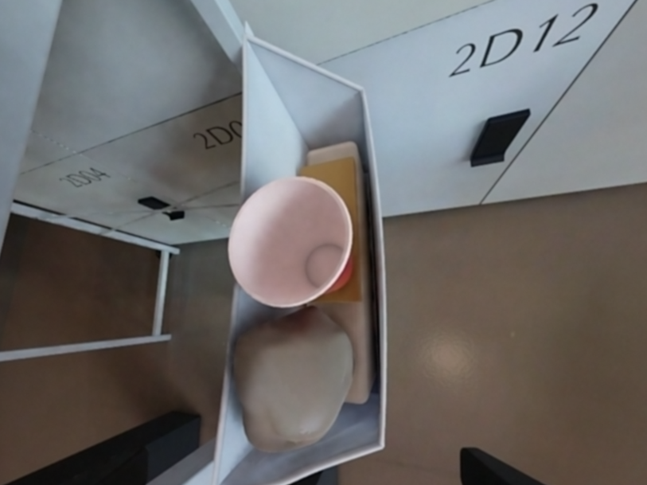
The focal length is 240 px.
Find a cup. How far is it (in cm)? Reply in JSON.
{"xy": [304, 221], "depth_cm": 23.1}
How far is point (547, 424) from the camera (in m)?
0.551
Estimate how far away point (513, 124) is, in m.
0.364
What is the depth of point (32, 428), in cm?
118.0
